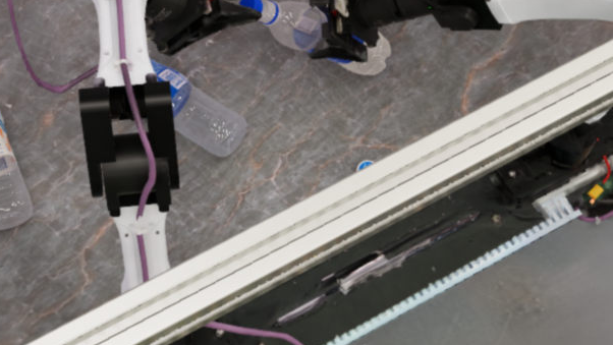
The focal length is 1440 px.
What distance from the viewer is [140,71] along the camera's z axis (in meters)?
1.44

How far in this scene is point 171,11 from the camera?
1.67m

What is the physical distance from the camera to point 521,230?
1.88 meters

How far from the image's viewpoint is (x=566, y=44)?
6.583 ft

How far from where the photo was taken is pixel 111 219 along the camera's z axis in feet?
6.11

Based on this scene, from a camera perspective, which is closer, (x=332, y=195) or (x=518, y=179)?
(x=332, y=195)

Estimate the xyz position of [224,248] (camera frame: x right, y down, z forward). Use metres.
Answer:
(-0.045, 0.042, 0.792)

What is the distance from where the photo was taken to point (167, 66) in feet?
6.43

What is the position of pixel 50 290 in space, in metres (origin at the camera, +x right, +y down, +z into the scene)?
(-0.324, 0.149, 1.819)

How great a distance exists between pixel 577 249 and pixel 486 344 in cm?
18.3

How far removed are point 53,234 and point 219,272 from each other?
1.09 metres

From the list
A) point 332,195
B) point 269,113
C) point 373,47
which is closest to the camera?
point 332,195

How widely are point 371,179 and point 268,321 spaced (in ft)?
3.35

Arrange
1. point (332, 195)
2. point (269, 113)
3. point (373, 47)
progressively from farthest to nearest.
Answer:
point (269, 113)
point (373, 47)
point (332, 195)

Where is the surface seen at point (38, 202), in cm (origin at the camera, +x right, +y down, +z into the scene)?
(-34.9, 3.8, 186.8)

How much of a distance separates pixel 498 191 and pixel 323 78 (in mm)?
284

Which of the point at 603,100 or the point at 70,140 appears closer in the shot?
the point at 603,100

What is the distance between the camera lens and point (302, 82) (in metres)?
1.96

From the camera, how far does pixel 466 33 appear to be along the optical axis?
78.98 inches

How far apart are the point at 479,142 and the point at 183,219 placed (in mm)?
1076

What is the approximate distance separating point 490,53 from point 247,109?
0.35m

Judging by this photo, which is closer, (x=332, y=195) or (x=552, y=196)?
(x=332, y=195)

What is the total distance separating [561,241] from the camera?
1.88m
